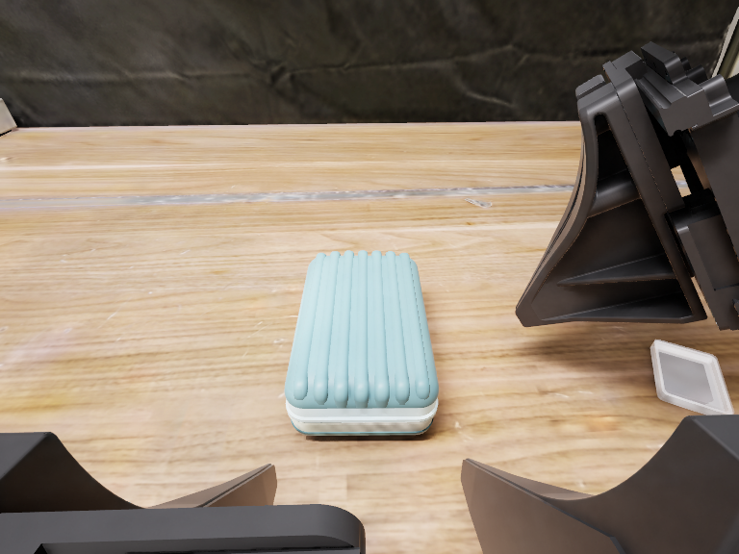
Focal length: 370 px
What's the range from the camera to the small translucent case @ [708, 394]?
21.3 cm
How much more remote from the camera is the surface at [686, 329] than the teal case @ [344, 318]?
5.9 cm
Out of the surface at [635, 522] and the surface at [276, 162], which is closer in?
the surface at [635, 522]
